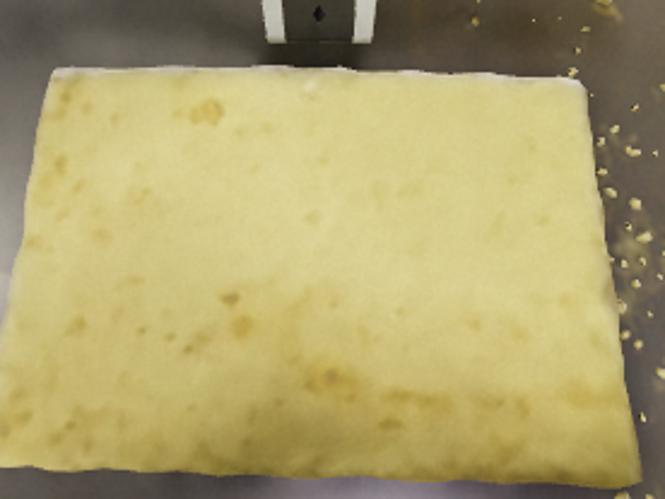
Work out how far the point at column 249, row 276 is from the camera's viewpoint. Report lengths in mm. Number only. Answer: 88
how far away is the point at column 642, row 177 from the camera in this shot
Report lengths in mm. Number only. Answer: 115
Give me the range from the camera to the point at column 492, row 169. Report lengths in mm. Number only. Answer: 101
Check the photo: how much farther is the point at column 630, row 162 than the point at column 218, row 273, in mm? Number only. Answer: 28
